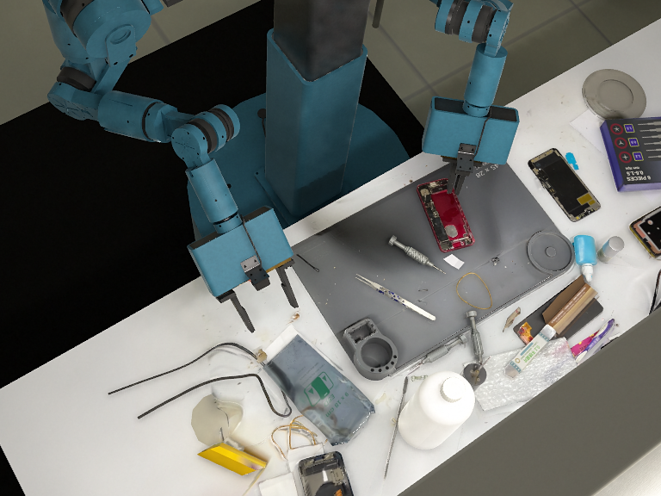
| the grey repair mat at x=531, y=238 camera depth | 1.52m |
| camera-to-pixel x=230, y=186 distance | 2.05m |
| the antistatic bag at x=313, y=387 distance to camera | 1.38m |
